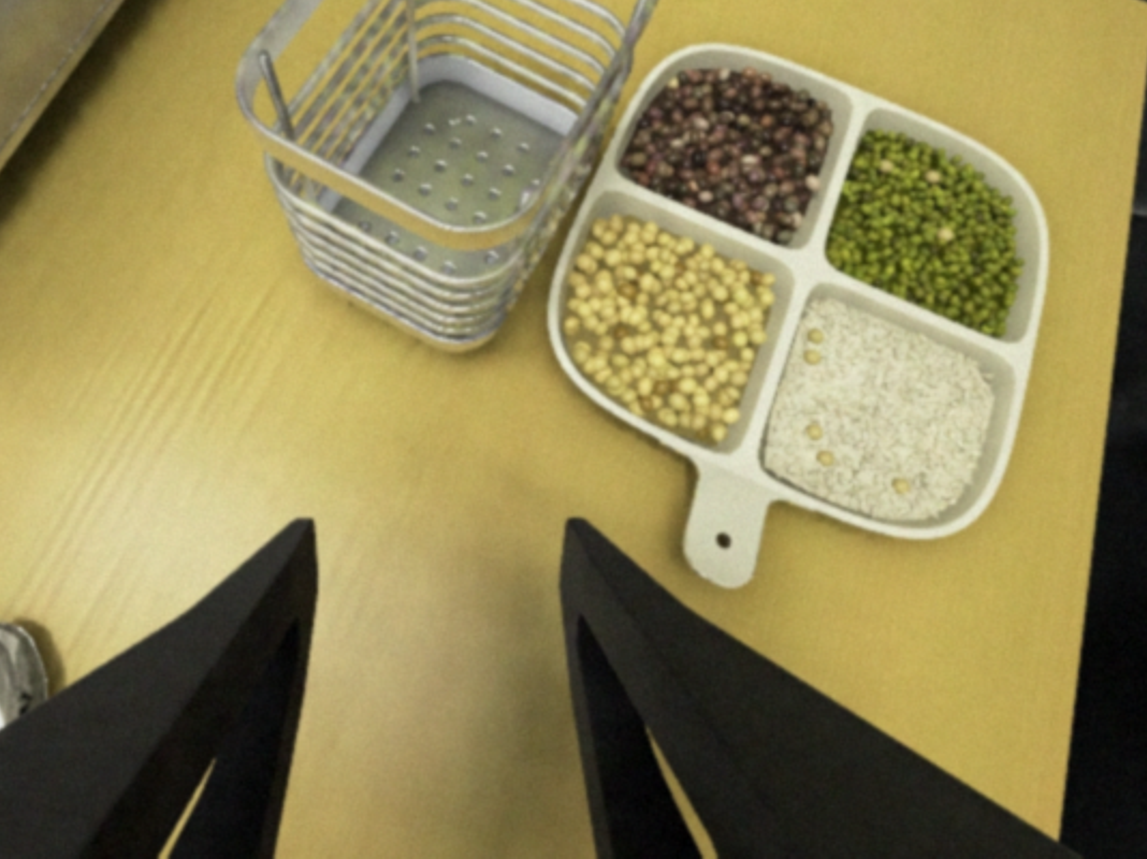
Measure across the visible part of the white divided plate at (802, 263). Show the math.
Physical size: about 16.5 cm
Edge pixels: (565, 244), (1015, 431)
Size in the image = sqrt((1015 - 565)^2 + (431 - 244)^2) = 487 px
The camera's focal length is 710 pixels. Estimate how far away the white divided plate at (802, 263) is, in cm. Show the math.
Depth = focal length * physical size / size in the image = 710 * 16.5 / 487 = 24.1 cm
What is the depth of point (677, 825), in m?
0.088
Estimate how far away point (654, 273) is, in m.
0.255
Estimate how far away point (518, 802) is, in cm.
21.3
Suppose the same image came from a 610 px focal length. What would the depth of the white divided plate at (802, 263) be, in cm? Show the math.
Depth = focal length * physical size / size in the image = 610 * 16.5 / 487 = 20.7 cm
